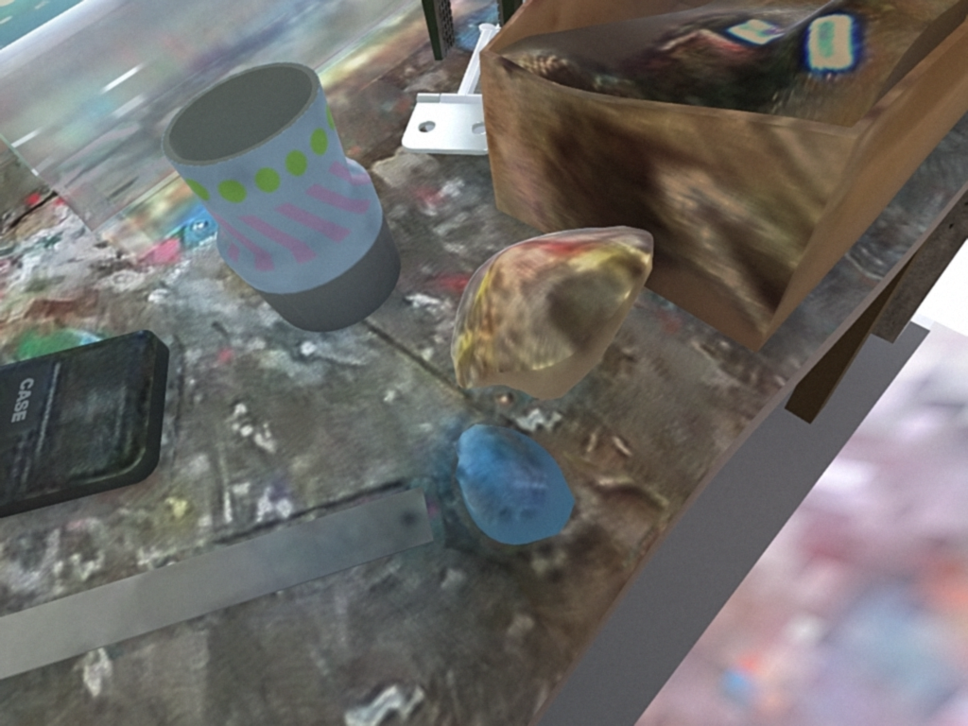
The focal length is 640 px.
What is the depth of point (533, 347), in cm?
23.0
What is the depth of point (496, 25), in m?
0.430
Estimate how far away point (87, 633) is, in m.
0.258
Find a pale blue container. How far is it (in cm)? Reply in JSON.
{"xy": [332, 271], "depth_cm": 29.5}
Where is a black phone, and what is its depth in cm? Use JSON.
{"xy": [89, 410], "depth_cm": 30.6}
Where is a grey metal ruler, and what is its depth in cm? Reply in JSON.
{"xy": [306, 546], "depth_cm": 26.3}
